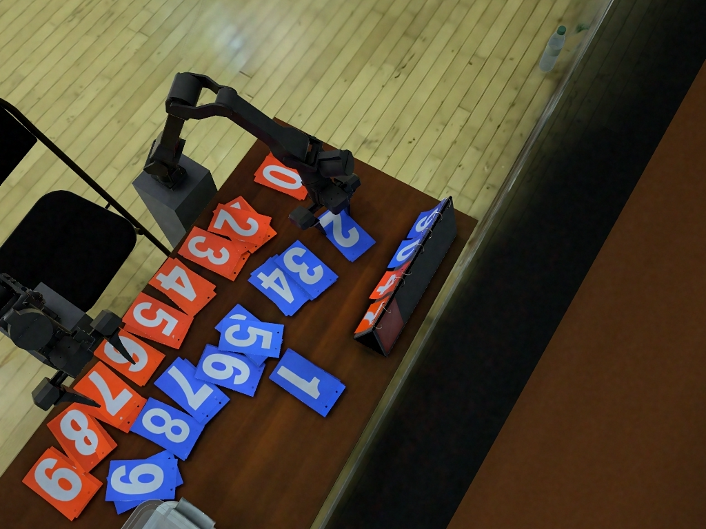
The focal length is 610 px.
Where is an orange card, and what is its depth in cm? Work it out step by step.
Location: (170, 273)
Opposite edges: (173, 298), (190, 270)
Size in pixels = sqrt((190 - 173)^2 + (298 - 270)^2) = 33 px
Actual size: about 7.9 cm
Depth = focal length * actual size / size in pixels = 610 * 7.9 / 33 = 146.0 cm
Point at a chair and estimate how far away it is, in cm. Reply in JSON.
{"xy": [78, 233], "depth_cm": 191.9}
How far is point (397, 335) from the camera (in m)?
1.396
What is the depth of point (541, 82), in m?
2.613
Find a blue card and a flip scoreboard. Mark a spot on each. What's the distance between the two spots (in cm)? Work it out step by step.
Blue card: at (271, 283), depth: about 144.9 cm
Flip scoreboard: at (425, 259), depth: about 136.9 cm
Offset across the image: about 35.7 cm
Depth offset = 144.9 - 136.9 = 8.0 cm
Total distance = sqrt(offset across the image^2 + depth offset^2) = sqrt(35.7^2 + 8.0^2) = 36.6 cm
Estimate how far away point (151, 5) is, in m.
2.755
